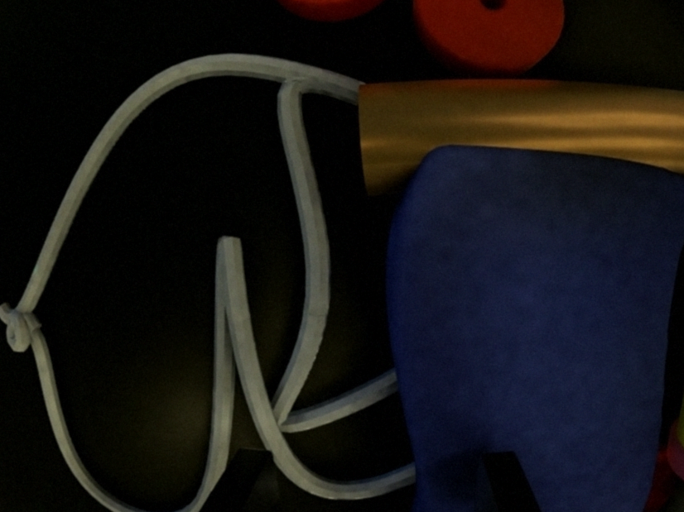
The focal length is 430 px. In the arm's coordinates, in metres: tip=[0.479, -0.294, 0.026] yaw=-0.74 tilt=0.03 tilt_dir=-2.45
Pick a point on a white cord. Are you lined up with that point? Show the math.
White cord: at (269, 423)
Where the gripper would land: (380, 424)
Gap right in the picture ≈ -0.027 m
Gap up in the picture ≈ 0.005 m
Picture right, in the arm's axes = (cos(yaw), sin(yaw)) = (cos(-0.74), sin(-0.74)) = (0.738, -0.674)
Picture up, in the arm's axes = (-sin(yaw), cos(yaw)) = (0.674, 0.738)
Move = gap right * picture right + gap up * picture up = -0.027 * (0.738, -0.674) + 0.005 * (0.674, 0.738) = (-0.017, 0.022) m
Target = tip + move = (0.479, -0.294) + (-0.017, 0.022) = (0.462, -0.272) m
Length of the move = sqrt((-0.017)^2 + 0.022^2) = 0.028 m
Lined up (within 0.02 m)? 0.028 >= 0.02, so no
